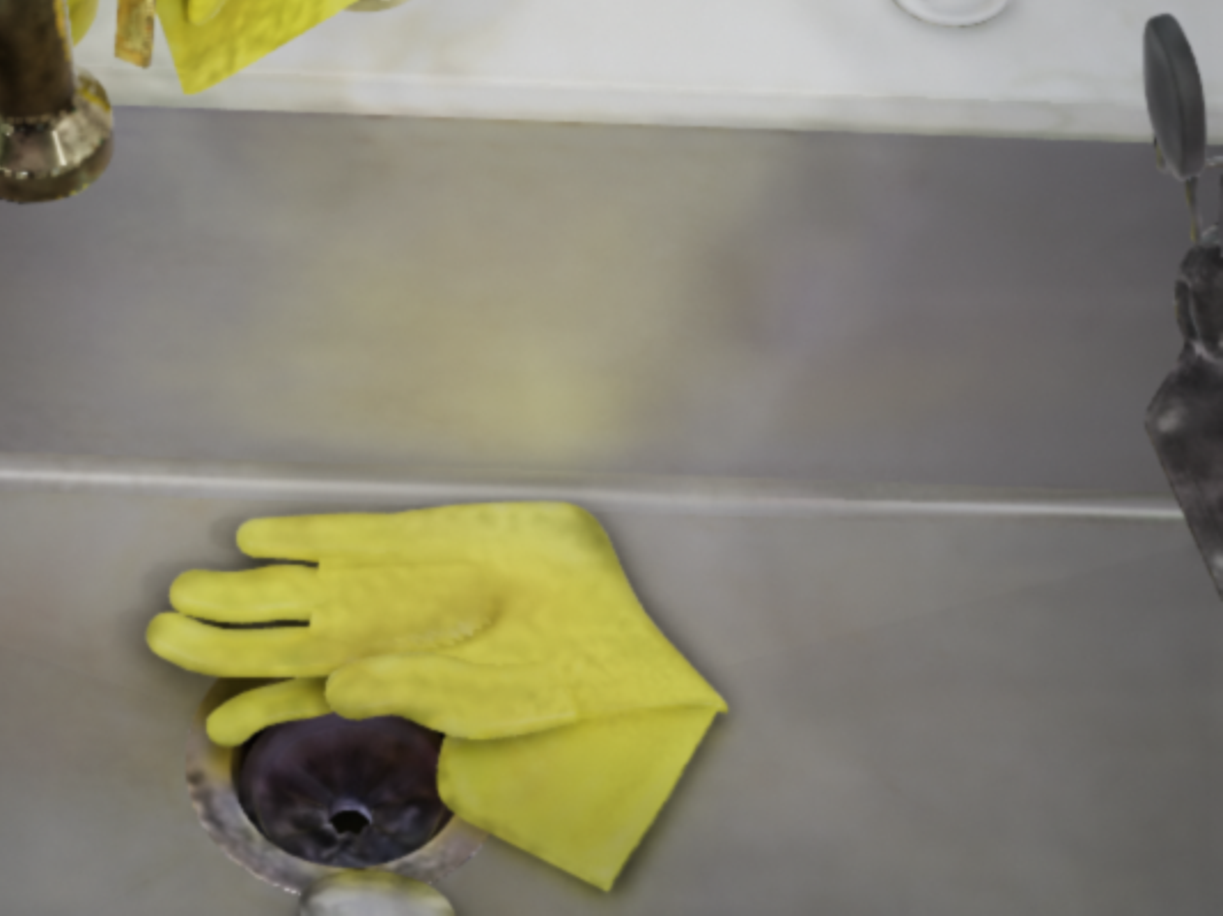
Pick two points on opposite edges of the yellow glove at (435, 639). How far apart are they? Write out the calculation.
True span ≈ 18.3 cm
Opposite edges: (248, 569), (701, 739)
Apparent span = √((701 - 248)² + (739 - 569)²) = 484 px
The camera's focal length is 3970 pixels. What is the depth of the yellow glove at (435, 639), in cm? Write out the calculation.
Depth = focal length · true span / apparent span = 3970 · 18.3 / 484 = 150.1 cm
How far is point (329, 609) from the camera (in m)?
1.497
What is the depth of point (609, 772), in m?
1.478
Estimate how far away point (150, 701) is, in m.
1.499
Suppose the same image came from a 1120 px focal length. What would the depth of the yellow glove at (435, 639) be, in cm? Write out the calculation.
Depth = focal length · true span / apparent span = 1120 · 18.3 / 484 = 42.3 cm
